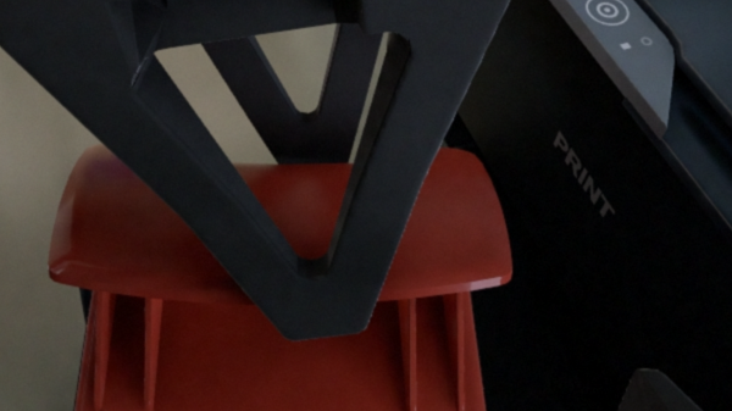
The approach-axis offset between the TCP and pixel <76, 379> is 14 centimeters.
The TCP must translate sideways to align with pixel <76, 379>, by 9 centimeters to the left.
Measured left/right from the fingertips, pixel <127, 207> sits 3 centimeters to the left.
